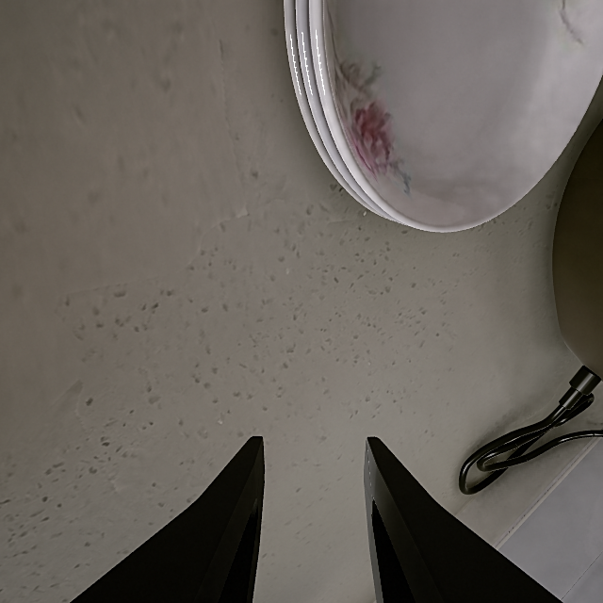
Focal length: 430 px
Input: If you measured straight from the spot at <479, 282> to the black power cord near <570, 407> with a ruler, what would you get? I need it in centimetres.
Output: 17.6 centimeters
Input: Please report the distance between the lens and the black power cord near <570, 407>. I need it in centimetres.
Output: 36.1 centimeters
Input: Which is closest to the camera between the spot at <113, 105> and the spot at <286, 502>?
Output: the spot at <113, 105>
Input: Please report the distance between the lens and the spot at <314, 157>. I need it in centimetres.
Output: 17.6 centimeters
Input: Judging by depth only, is the spot at <232, 479> nearer to the viewer than the spot at <57, 393>?
Output: yes
